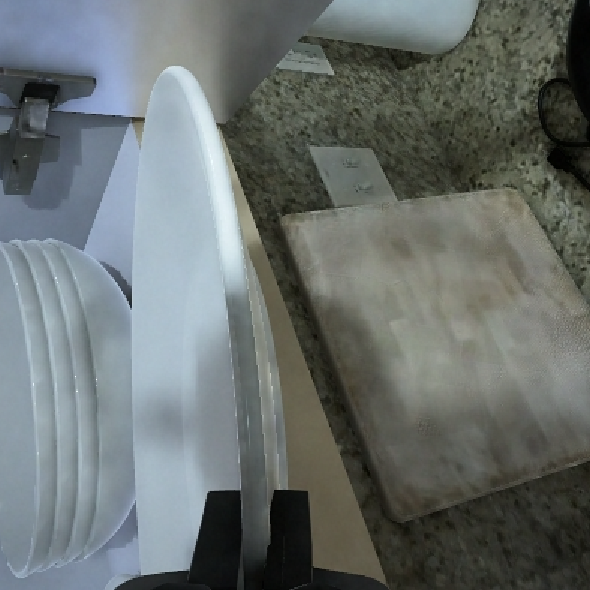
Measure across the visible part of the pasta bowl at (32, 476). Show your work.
Actual span ≈ 19.4 cm
Edges: (4, 242), (29, 573)
Span in pixels = √((29 − 4)² + (573 − 242)²) = 332 px
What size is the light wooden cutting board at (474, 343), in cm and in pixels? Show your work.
Actual span ≈ 37.7 cm
Edges: (418, 197), (527, 480)
Span in pixels = √((527 − 418)² + (480 − 197)²) = 303 px
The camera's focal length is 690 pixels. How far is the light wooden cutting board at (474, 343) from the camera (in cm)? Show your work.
Depth = focal length × actual span ÷ span in pixels = 690 × 37.7 ÷ 303 = 85.9 cm
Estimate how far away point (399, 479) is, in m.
0.703
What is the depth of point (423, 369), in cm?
78.2
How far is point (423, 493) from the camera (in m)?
0.701
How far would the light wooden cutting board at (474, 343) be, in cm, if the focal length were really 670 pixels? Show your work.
Depth = focal length × actual span ÷ span in pixels = 670 × 37.7 ÷ 303 = 83.4 cm
